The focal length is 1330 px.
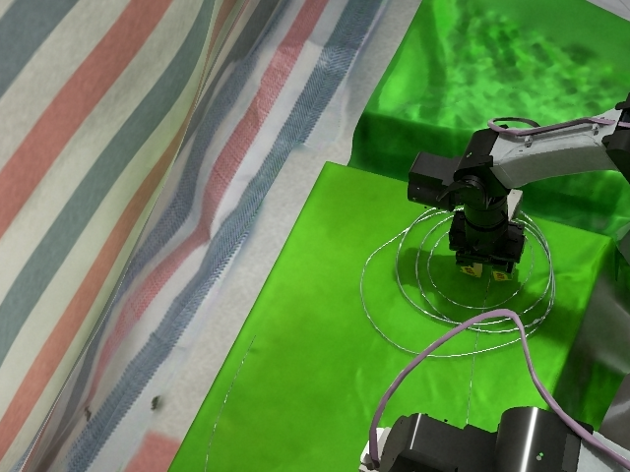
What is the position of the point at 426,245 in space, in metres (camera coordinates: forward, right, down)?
(1.922, 0.161, 0.014)

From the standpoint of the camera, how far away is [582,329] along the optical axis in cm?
184.4

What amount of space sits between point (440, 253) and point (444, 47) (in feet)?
1.26

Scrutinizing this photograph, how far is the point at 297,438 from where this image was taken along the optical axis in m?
1.77

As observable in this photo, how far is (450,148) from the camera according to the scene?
204.1 cm

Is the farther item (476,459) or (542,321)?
(542,321)

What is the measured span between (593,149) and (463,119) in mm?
520

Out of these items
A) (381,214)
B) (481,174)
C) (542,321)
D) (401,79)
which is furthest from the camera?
(401,79)

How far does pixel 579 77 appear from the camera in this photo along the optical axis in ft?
6.73

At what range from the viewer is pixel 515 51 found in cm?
209.5

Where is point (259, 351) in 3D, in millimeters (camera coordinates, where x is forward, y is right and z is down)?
(1852, -77, 161)

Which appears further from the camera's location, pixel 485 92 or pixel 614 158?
pixel 485 92

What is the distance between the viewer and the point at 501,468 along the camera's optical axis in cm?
111.5

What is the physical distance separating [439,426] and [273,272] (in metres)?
0.79

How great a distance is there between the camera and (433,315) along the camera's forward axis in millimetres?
1853

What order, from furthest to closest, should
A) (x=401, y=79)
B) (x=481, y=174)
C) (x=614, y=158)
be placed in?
(x=401, y=79) → (x=481, y=174) → (x=614, y=158)

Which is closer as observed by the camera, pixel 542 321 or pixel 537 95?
pixel 542 321

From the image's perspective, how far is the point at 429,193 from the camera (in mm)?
1733

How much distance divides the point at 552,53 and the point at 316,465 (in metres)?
0.77

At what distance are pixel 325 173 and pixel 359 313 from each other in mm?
257

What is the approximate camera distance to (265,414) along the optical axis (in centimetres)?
179.4

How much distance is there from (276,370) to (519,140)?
1.576 feet

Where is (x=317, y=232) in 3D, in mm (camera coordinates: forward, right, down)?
(1957, 4, -5)
